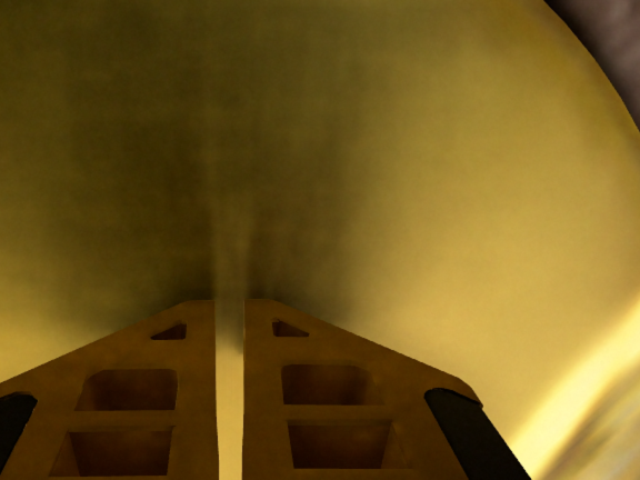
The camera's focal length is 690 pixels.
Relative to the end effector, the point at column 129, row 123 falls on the left.
